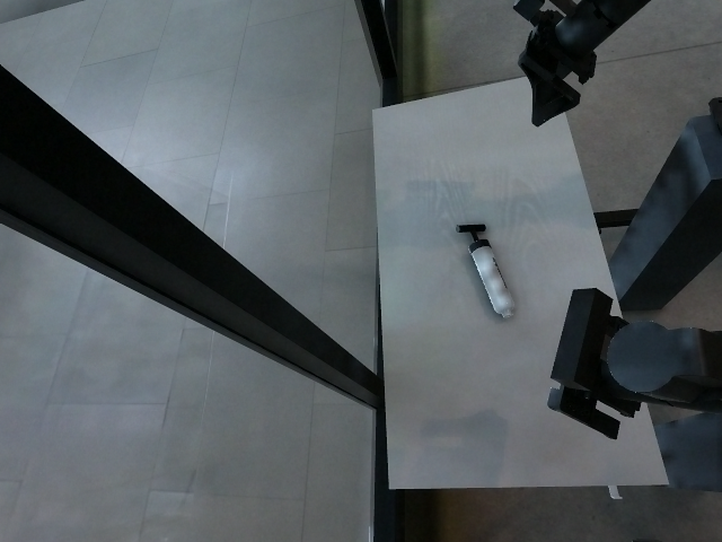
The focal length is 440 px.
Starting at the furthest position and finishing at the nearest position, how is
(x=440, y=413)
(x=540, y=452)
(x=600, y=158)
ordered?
(x=600, y=158) → (x=440, y=413) → (x=540, y=452)

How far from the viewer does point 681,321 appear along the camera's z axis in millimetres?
1360

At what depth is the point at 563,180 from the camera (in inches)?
33.28

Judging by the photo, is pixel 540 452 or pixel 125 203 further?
pixel 540 452

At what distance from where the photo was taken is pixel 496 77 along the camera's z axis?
1.92m

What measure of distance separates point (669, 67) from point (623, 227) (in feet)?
2.41

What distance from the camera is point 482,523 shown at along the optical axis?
1286mm

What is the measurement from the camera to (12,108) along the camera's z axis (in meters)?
0.27

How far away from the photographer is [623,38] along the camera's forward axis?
5.999 ft

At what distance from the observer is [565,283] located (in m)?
0.77

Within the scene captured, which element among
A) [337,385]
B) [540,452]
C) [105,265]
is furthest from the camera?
[337,385]

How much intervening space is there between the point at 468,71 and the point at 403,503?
68.63 inches

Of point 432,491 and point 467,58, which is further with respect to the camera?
point 467,58

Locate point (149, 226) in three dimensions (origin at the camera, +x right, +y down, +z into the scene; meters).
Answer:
(-0.178, -0.037, 0.373)

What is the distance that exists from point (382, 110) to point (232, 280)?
2.267 feet

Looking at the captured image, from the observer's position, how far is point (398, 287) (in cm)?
84.6

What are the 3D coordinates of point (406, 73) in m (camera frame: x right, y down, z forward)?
(0.213, -0.916, 2.066)

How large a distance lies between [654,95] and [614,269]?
2.678 ft

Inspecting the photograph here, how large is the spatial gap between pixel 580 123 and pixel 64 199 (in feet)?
6.05

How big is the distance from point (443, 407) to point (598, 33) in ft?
1.88

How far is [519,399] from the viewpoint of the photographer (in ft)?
2.34

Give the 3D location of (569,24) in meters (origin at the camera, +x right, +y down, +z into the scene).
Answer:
(0.261, -0.310, 0.557)

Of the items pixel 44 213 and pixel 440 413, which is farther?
pixel 440 413
